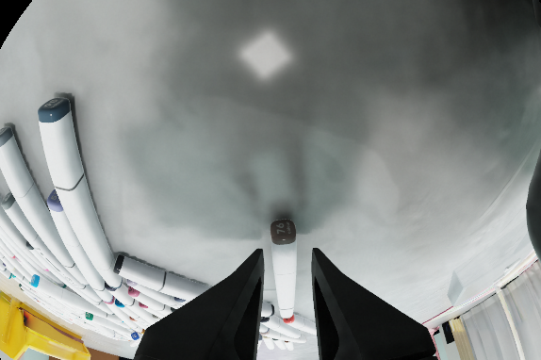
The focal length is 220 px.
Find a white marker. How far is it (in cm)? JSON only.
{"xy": [286, 246], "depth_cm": 11.1}
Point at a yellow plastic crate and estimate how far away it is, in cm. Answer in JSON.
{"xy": [85, 355], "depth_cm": 48.3}
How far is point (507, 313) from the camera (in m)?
0.47
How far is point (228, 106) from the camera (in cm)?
7.1
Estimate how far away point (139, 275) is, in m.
0.13
